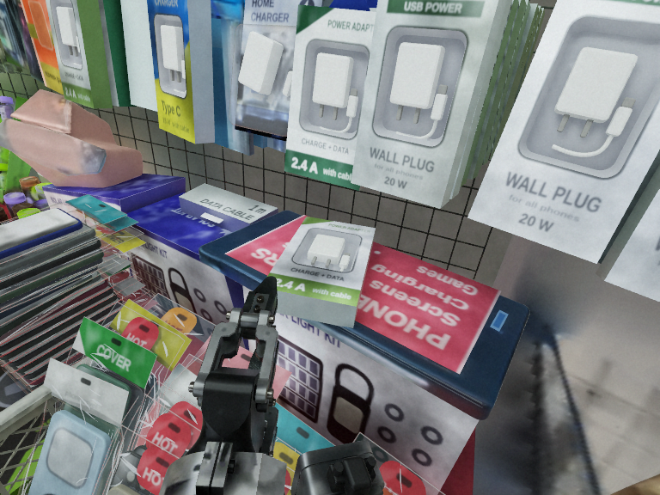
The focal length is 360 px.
Operator: From the light blue phone case packet located at 81,435, how far is the charger box located at 320,283 (centimetres)?
Robot: 27.9 centimetres.
Operator: Is the charger box located at 320,283 in excess of 80 centimetres from the lens?
Robot: No.
Operator: Camera distance of the light blue phone case packet located at 81,435 (centimetres)?
Robot: 35.2 centimetres.
Operator: how much behind point 638,5 is the white basket located at 29,412
Give it in centimetres.
Robot: 11.9 centimetres.
Operator: What distance is point 449,13 from the camera at (centimetres)?
Robot: 25.9 centimetres.
